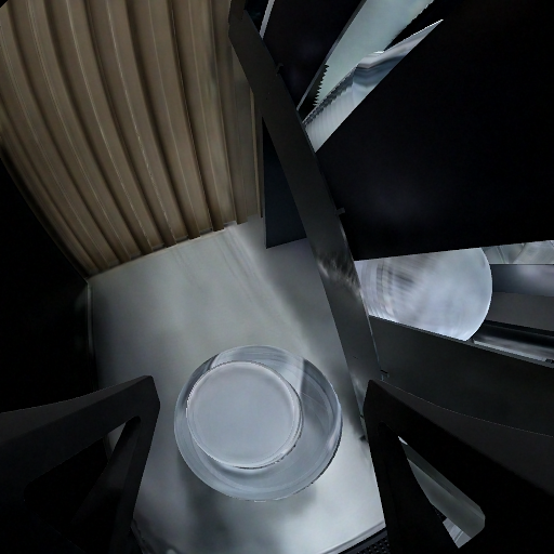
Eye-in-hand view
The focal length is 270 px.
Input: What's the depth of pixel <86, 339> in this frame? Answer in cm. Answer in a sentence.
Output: I'd estimate 26.6 cm.
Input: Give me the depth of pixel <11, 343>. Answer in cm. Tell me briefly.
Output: Close to 13.2 cm.
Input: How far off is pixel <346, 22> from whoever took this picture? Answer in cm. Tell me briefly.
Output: Depth: 7.5 cm.
